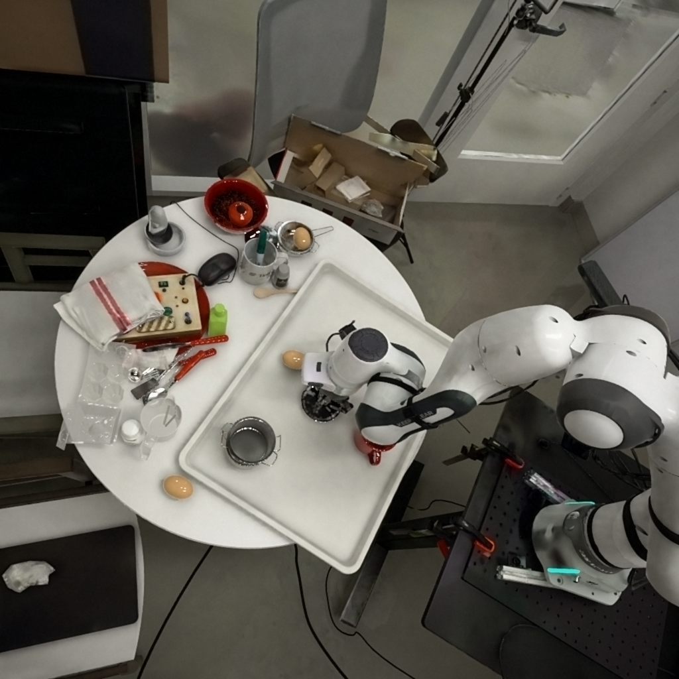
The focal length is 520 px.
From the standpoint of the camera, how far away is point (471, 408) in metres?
0.80

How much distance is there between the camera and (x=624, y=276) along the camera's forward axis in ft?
8.08

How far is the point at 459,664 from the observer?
1801 mm

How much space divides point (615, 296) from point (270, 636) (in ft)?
4.74

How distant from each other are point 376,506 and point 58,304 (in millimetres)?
845

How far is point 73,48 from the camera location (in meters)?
1.13

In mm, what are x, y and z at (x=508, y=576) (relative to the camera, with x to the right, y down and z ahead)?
(342, 480, 1058)

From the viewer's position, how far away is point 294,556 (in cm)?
179.3

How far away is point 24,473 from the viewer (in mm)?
1148

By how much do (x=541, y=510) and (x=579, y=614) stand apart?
8.86 inches

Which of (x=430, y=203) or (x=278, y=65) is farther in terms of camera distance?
(x=430, y=203)

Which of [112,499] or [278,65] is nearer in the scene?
[112,499]

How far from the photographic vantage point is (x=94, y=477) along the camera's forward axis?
135.4 cm

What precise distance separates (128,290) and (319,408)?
19.88 inches

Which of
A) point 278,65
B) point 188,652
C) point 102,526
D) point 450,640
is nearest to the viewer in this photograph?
point 450,640

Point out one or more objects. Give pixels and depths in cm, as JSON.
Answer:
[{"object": "white red striped towel", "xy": [107, 296], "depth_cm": 115.1}, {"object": "clear plastic packaging", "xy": [85, 417], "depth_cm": 108.5}, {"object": "red bowl", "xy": [245, 189], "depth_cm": 139.8}]

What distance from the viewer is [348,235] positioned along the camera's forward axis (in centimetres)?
147.6

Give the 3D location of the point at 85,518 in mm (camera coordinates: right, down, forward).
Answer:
(-642, 451, 1318)
